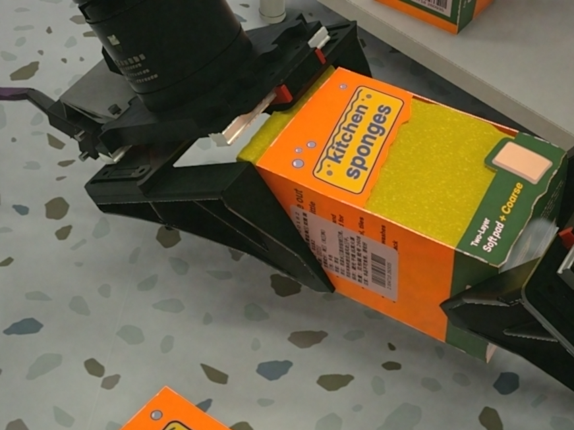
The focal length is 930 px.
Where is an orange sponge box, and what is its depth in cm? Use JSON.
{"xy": [402, 218], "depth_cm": 37.1}
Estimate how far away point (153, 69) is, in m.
0.397
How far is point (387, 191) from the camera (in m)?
0.382
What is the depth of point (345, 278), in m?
0.418
